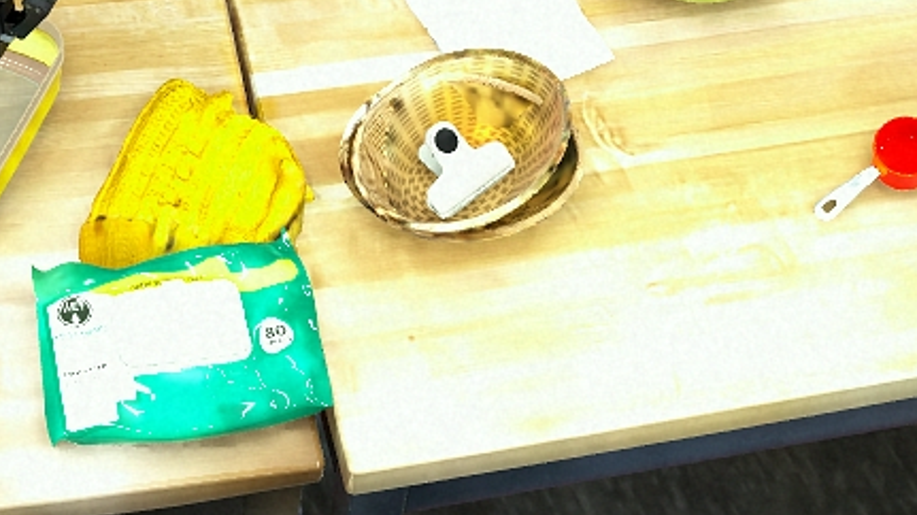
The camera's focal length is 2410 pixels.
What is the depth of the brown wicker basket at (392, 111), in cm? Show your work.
Real span ≈ 20.9 cm
Edges: (359, 190), (565, 87)
Apparent span = √((565 − 359)² + (190 − 87)²) = 230 px
Depth = focal length × real span / apparent span = 2410 × 20.9 / 230 = 219.0 cm
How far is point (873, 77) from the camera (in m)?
2.28
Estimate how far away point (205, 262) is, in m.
2.02
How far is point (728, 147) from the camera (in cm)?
221.5
